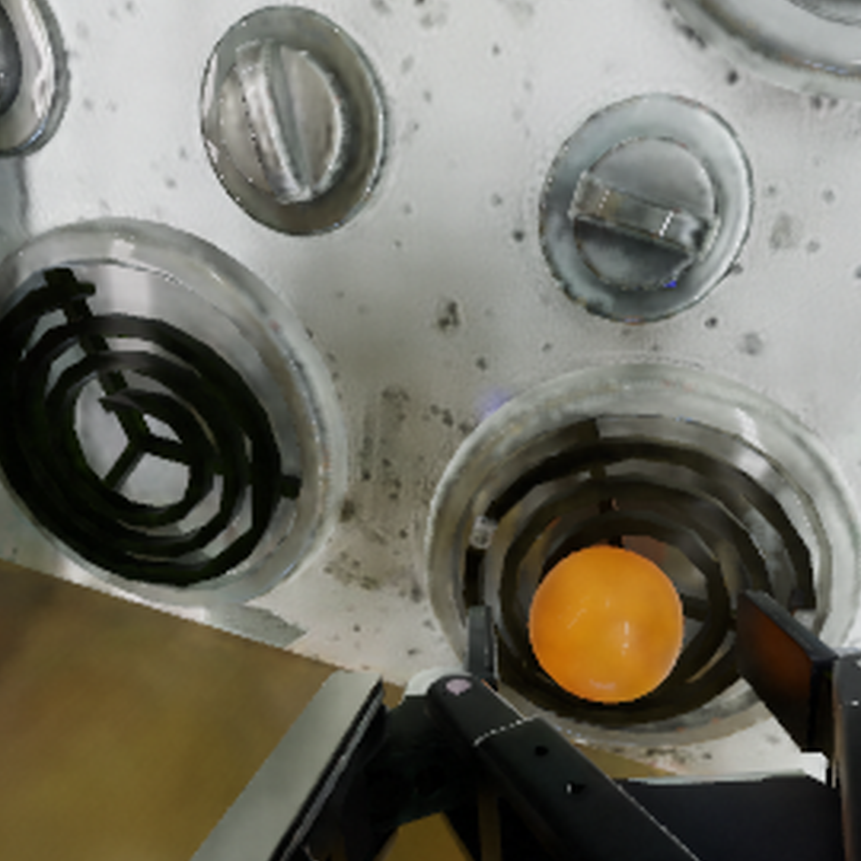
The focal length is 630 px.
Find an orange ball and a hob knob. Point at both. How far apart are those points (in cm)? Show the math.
Orange ball: pixel (588, 610), depth: about 15.7 cm
Hob knob: pixel (639, 180), depth: about 14.9 cm
Gap in the image plane: about 10.5 cm
Depth gap = 15.7 - 14.9 = 0.8 cm
Straight-line distance = sqrt(gap in the image plane^2 + depth gap^2) = sqrt(10.5^2 + 0.8^2) = 10.5 cm
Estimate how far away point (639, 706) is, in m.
0.206
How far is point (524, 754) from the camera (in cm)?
8.9
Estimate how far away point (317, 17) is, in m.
0.154
